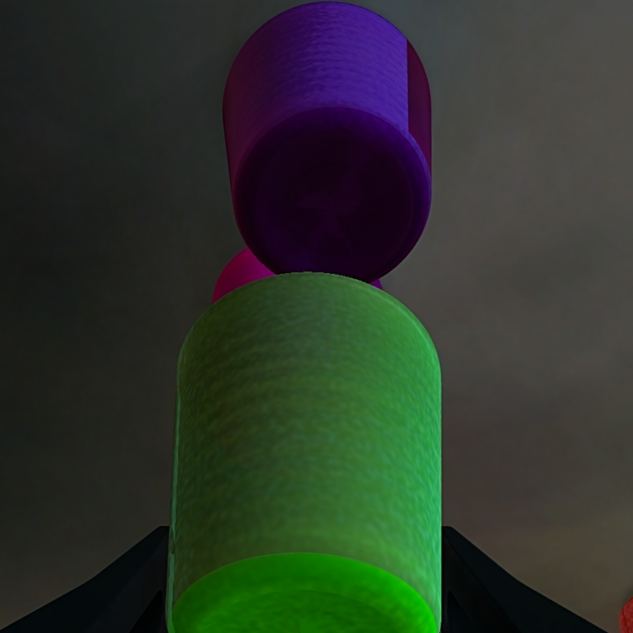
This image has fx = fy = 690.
For a straight-on approach to the purple plastic cup at (349, 142), what lateral and vertical repositioning does the gripper need first? No need to be exact. Don't use digits.

Right: one centimetre, then up: eight centimetres

Given the gripper's current pointing direction, how far ahead of the fingertips is the purple plastic cup at (349, 142)? No need to be exact. Don't use digits.

Six centimetres

